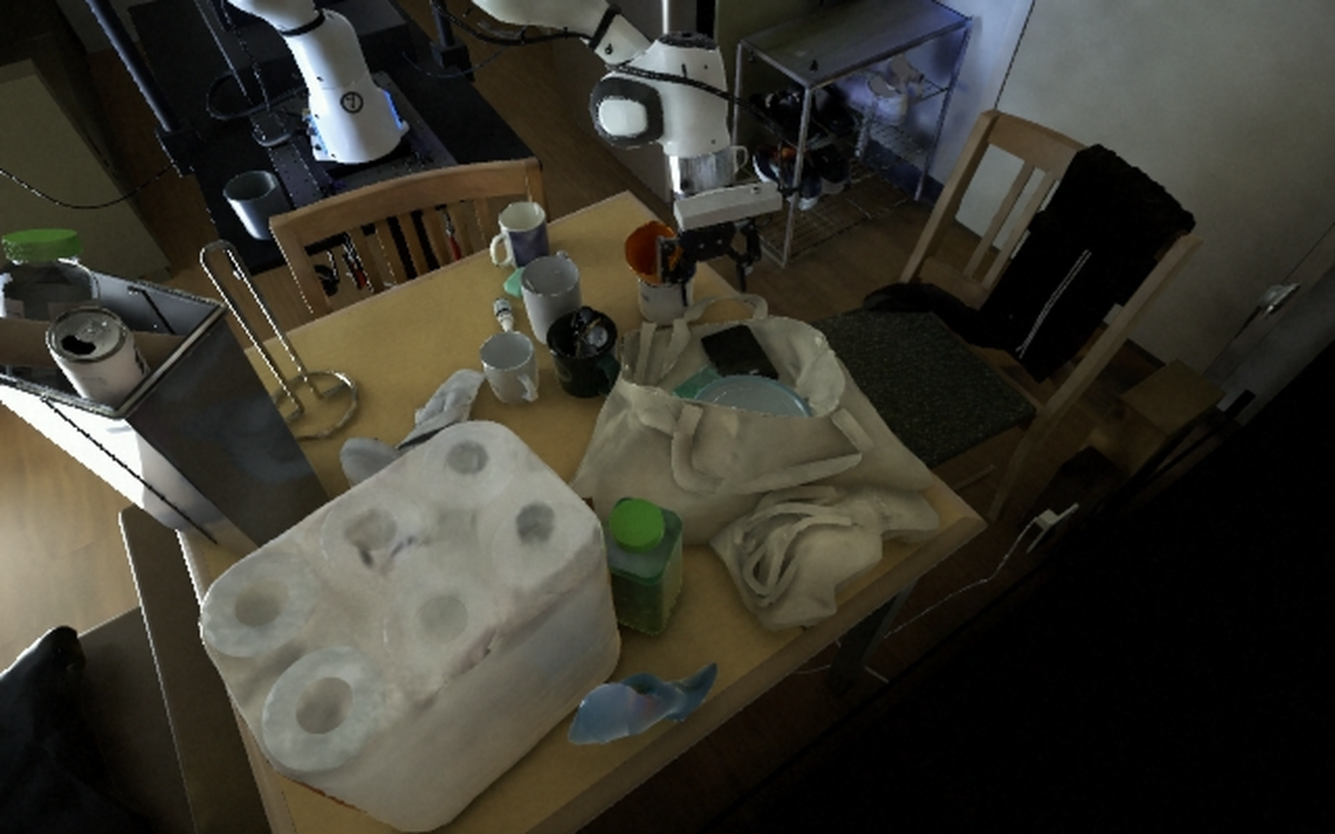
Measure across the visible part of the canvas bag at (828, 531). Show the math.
Real size: about 23.2 cm
Opposite edges: (742, 599), (884, 488)
Size in the image = sqrt((884 - 742)^2 + (599 - 488)^2) = 180 px
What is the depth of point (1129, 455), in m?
1.579
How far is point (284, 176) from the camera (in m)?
1.428
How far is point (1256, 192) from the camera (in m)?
1.731
